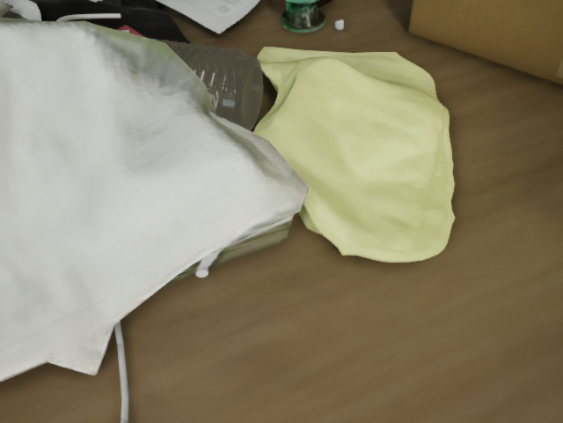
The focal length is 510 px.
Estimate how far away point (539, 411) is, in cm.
25.6
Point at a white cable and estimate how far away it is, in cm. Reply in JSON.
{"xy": [119, 337], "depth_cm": 28.9}
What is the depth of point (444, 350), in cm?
27.9
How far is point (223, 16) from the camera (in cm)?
49.3
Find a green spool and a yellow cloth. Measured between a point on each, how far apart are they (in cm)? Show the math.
Green spool: at (298, 19), depth: about 48.8 cm
Yellow cloth: at (367, 115), depth: about 37.0 cm
Gap in the image plane: about 12.2 cm
Depth gap = 48.8 - 37.0 = 11.8 cm
Straight-line distance = sqrt(gap in the image plane^2 + depth gap^2) = sqrt(12.2^2 + 11.8^2) = 17.0 cm
